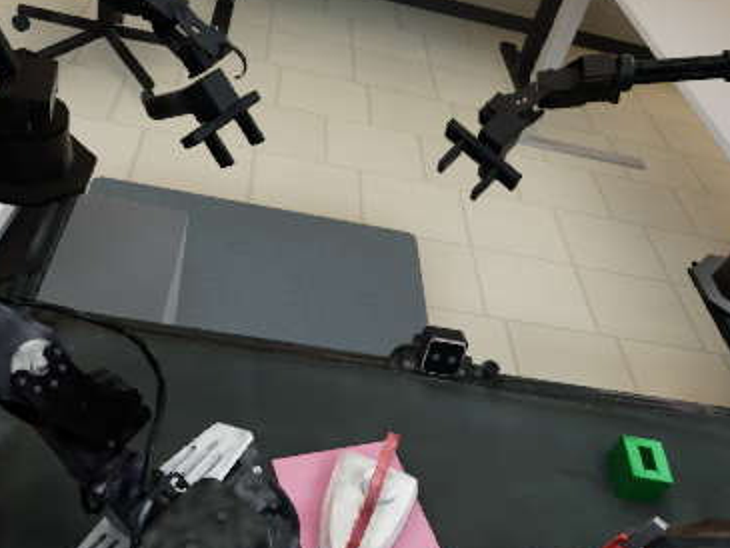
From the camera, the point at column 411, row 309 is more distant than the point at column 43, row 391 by 6 feet.
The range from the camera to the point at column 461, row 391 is 3 feet.
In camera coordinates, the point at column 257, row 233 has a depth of 7 feet.
